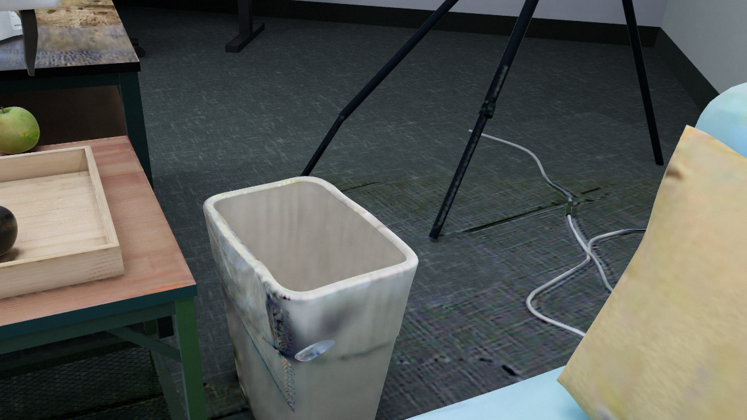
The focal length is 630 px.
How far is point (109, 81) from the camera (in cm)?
103.0
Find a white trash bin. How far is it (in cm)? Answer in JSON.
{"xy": [348, 300], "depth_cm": 82.7}
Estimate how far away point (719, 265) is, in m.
0.389
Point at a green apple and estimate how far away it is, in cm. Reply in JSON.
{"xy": [1, 134], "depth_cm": 87.4}
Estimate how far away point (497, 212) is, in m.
1.841
